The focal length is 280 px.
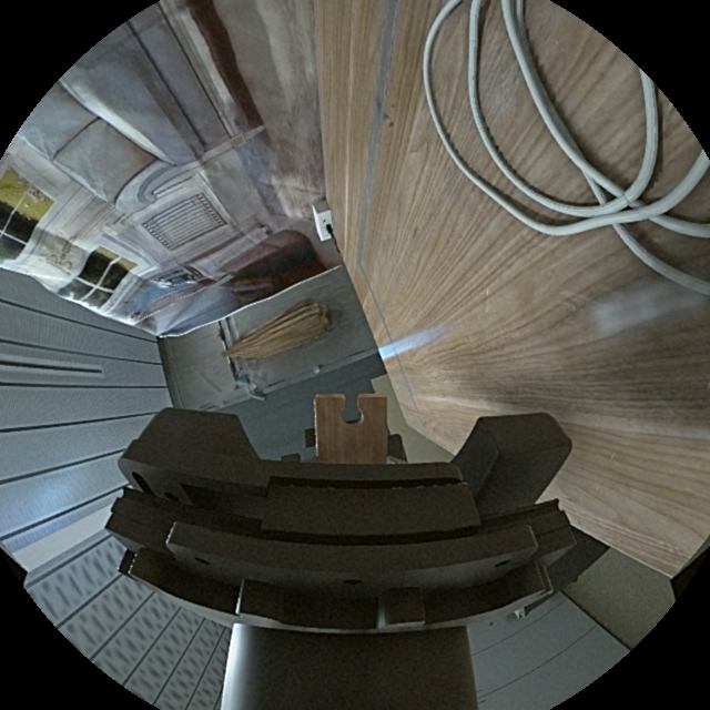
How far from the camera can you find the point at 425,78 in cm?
13.5

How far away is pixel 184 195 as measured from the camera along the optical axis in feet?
1.554

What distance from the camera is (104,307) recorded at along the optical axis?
0.639 meters

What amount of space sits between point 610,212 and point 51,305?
196.2cm

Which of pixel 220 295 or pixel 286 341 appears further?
pixel 286 341

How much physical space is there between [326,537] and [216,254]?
88.2 centimetres

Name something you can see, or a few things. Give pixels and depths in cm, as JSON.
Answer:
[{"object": "white power outlet box", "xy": [322, 221], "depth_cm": 79.0}]

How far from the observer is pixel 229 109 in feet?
1.068

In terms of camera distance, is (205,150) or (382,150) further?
(205,150)

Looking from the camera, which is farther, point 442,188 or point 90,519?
point 90,519

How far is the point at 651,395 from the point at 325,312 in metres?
1.998

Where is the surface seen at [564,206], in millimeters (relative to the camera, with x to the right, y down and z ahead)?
(107, -76, 100)

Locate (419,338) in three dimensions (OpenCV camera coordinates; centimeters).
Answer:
(10.5, -2.6, 44.5)

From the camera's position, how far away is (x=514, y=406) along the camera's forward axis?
0.231 m

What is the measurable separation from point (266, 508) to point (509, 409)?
0.266 meters

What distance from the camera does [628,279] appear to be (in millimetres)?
84

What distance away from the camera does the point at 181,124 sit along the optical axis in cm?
29.6

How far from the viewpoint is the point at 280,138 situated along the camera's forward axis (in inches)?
17.81
